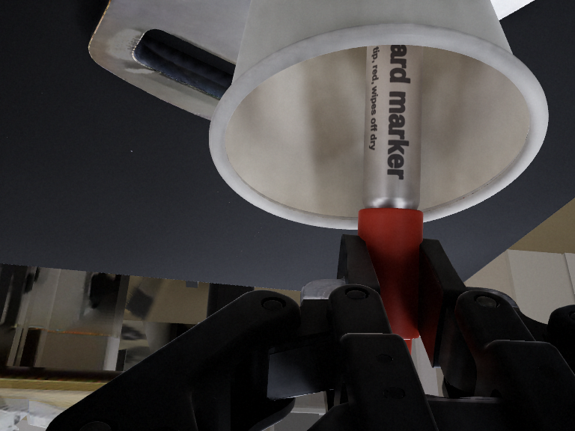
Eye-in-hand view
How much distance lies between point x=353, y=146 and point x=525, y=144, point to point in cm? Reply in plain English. About 6.6 centimetres.
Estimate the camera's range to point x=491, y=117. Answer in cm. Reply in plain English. 17.2 centimetres or so.
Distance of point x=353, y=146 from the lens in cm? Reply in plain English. I'd estimate 20.3 centimetres.
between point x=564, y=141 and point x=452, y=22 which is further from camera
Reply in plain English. Point x=564, y=141, I'd say.
